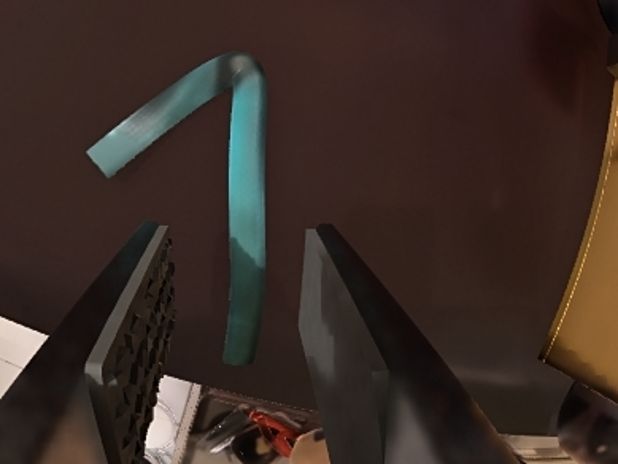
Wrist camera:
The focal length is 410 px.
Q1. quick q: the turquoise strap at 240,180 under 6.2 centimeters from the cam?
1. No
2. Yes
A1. 1

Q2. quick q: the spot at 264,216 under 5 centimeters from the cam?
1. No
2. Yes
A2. 1

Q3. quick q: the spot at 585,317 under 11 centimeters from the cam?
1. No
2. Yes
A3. 1

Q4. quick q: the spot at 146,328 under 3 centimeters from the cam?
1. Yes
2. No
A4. 2

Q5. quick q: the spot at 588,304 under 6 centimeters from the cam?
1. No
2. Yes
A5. 1

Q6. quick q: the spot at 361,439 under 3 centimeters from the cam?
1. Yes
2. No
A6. 2

